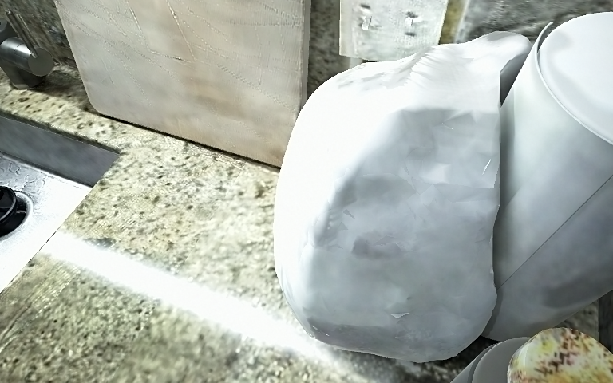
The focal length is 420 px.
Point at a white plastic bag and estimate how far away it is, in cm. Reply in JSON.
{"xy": [373, 242], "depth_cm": 32.1}
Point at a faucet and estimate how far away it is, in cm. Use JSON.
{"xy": [19, 66], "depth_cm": 64.2}
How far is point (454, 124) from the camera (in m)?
0.292
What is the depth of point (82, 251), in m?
0.514
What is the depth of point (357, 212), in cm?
31.1
